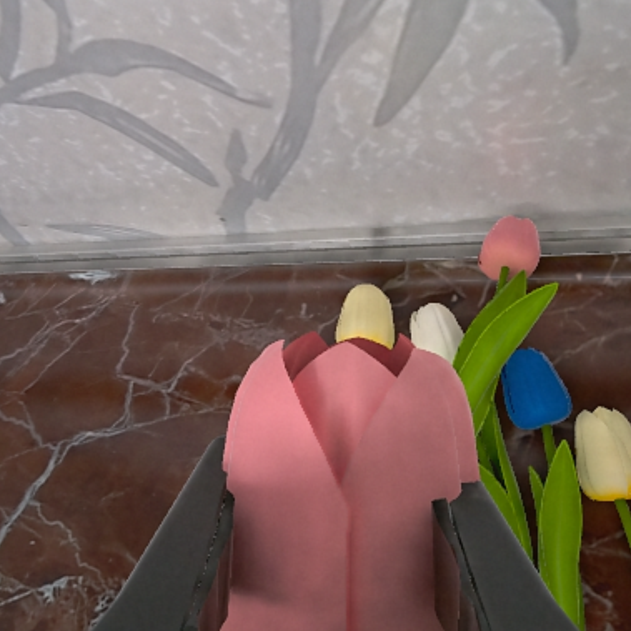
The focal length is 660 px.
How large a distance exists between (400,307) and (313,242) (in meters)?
0.101

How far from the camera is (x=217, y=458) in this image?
3.56 inches

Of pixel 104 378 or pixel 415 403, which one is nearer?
pixel 415 403

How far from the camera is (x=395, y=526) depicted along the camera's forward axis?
79mm

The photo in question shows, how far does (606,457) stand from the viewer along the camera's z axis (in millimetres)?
341

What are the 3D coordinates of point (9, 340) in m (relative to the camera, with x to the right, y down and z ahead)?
(-0.233, 0.018, 0.516)

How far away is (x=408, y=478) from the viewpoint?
7.9 centimetres

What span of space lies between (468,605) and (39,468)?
448 millimetres

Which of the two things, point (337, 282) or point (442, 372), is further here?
point (337, 282)

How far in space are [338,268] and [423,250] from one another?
0.065 m

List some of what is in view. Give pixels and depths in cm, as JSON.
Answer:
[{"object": "pink tulip", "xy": [310, 508], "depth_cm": 7.7}]

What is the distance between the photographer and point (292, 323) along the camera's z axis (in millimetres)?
460

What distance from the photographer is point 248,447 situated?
0.082 metres

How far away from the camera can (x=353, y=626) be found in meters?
0.078

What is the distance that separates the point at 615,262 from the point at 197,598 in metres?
0.412

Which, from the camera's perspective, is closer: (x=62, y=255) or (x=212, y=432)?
(x=212, y=432)

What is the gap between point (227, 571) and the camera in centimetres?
7.6

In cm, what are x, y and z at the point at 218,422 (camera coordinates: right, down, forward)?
(-6.3, 6.8, 44.2)
